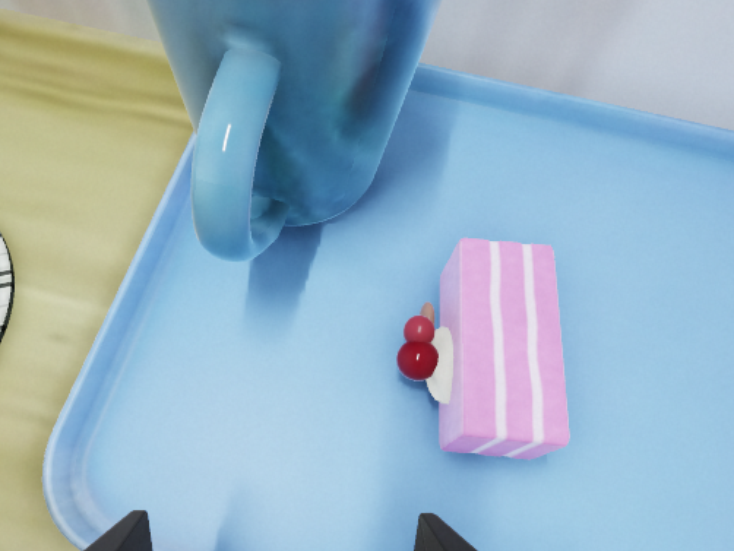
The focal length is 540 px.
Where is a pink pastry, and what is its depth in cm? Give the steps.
Location: (516, 331)
Edges: (469, 238), (488, 455)
Span in pixels = sqrt((488 - 469)^2 + (455 - 238)^2) = 218 px
Real span: about 6.8 cm
Depth = focal length * real span / span in pixels = 540 * 6.8 / 218 = 16.8 cm
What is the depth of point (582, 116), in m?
0.22
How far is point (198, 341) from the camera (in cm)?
18.7
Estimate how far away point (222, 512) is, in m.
0.17
